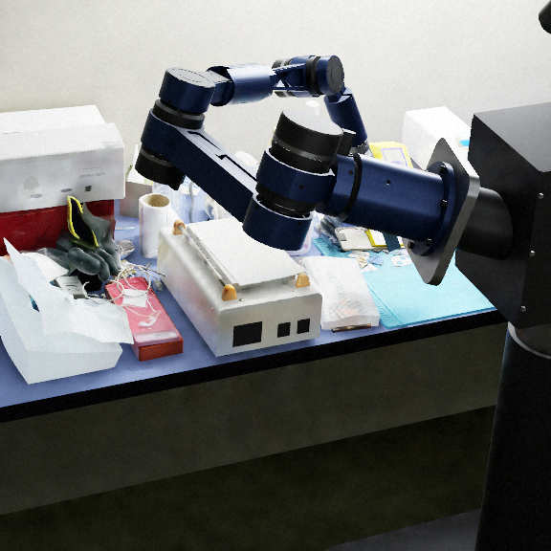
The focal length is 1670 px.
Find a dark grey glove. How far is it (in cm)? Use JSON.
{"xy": [90, 236], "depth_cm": 284.9}
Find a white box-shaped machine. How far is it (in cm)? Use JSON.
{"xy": [209, 311], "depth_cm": 269.7}
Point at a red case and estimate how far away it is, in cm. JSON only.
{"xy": [162, 331], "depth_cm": 270.9}
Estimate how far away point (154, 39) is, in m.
3.070
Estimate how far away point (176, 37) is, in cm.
308.8
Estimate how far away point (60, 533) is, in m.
3.450
